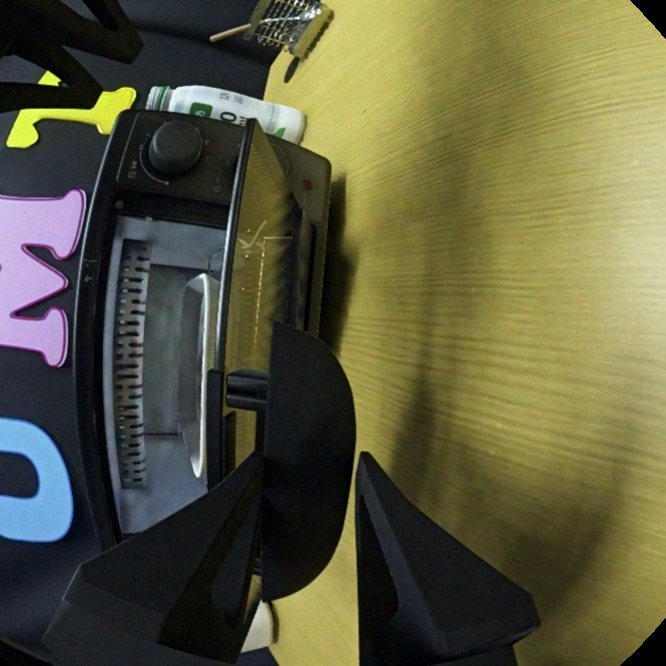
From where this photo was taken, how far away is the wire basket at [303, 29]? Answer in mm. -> 344 millimetres.
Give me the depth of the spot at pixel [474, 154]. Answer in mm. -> 144 millimetres.
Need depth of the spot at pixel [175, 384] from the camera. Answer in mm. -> 402 millimetres.
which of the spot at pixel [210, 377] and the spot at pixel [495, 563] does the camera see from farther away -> The spot at pixel [495, 563].
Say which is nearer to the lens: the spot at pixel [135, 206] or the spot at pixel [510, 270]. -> The spot at pixel [510, 270].
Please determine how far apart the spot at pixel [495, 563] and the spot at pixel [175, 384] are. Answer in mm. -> 423 millimetres.
